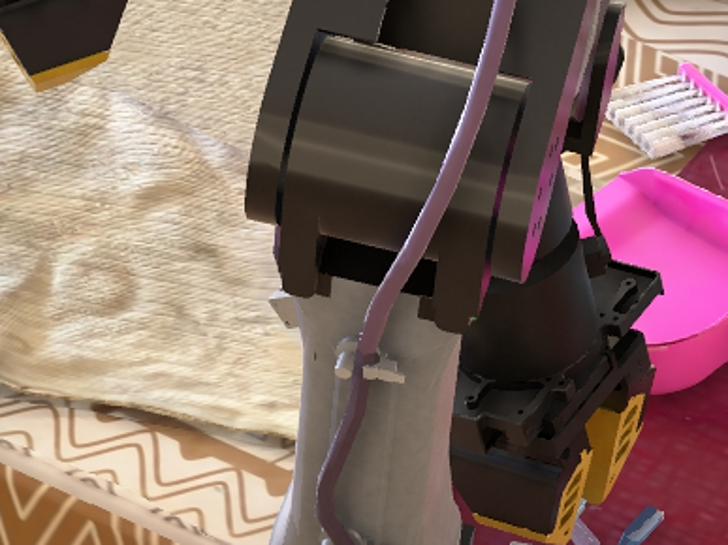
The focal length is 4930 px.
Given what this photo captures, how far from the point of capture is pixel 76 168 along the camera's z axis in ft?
7.121

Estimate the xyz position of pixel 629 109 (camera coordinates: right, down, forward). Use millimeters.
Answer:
(121, -74, 2247)

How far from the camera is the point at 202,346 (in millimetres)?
2079

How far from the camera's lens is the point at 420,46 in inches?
62.71

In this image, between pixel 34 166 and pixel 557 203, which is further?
pixel 34 166

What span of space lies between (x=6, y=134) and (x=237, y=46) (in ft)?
0.435

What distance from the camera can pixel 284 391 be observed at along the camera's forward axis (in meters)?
2.061

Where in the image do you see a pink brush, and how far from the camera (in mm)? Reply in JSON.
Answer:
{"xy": [642, 113], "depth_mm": 2246}

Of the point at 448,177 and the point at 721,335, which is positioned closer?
the point at 448,177

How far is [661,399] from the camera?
209.2cm

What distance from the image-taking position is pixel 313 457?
1652 millimetres

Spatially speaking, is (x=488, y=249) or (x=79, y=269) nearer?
(x=488, y=249)

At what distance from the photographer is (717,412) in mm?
2089

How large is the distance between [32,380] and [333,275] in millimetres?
490

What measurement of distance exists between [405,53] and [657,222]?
0.644 metres

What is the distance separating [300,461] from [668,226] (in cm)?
55.7

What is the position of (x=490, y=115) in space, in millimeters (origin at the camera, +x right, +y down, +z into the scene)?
(39, -49, 1532)

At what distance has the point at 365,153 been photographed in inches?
60.29
